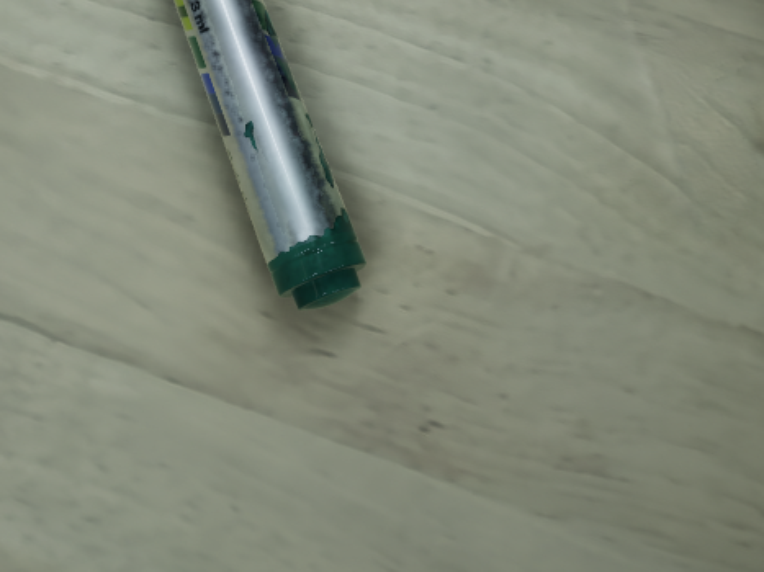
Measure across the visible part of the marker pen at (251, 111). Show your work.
Physical size ≈ 1.9 cm
Edge pixels: (217, 124), (300, 93)
Size in the image = √((300 - 217)² + (124 - 93)²) = 89 px
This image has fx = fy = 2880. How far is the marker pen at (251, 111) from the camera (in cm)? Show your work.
Depth = focal length · physical size / size in the image = 2880 · 1.9 / 89 = 61.5 cm
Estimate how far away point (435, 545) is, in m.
0.59
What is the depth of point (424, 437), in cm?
59.8
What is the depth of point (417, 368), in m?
0.60
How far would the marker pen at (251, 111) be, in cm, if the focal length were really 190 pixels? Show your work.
Depth = focal length · physical size / size in the image = 190 · 1.9 / 89 = 4.1 cm
